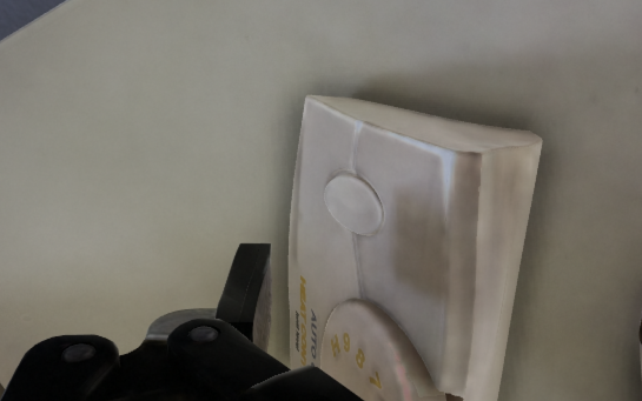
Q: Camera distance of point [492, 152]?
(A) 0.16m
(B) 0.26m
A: A
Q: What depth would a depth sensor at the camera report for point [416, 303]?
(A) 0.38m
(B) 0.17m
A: B
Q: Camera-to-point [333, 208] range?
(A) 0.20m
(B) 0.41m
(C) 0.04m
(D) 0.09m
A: A
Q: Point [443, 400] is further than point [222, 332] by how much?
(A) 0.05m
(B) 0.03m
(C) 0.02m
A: A
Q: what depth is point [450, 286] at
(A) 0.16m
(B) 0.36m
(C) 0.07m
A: A
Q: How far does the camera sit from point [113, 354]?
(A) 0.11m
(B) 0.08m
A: A
